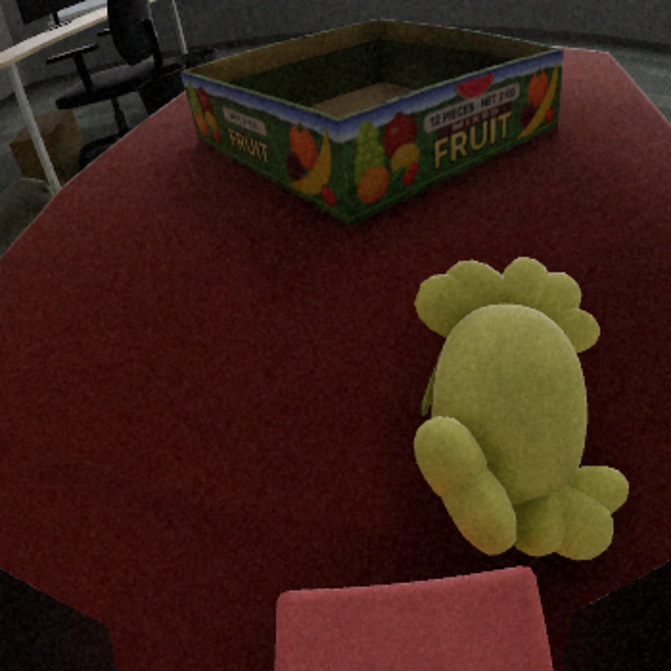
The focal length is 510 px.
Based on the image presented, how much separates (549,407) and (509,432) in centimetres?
1.6

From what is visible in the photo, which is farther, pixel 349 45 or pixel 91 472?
pixel 349 45

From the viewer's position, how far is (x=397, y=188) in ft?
1.092

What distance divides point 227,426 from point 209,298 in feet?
0.313

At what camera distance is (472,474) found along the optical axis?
14.2 cm

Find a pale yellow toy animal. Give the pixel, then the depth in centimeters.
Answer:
[491,459], 14.9 centimeters

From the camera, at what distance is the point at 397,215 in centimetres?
33.1

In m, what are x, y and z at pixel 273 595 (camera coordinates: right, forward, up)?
(-0.021, 0.166, -0.093)

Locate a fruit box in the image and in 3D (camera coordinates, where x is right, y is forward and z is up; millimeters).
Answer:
(399, 98), at (42, 292, 147)

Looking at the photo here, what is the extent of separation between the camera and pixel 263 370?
245 millimetres

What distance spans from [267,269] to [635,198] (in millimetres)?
270

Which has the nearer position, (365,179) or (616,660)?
(616,660)

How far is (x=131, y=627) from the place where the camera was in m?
0.157

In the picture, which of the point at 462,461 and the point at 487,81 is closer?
the point at 462,461

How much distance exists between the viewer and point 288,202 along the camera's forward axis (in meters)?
0.360

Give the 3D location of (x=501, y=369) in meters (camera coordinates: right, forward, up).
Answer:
(0.054, 0.161, -0.011)

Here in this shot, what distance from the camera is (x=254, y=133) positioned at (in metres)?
0.366

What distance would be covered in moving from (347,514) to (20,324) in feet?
0.825

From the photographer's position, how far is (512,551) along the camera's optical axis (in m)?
0.167
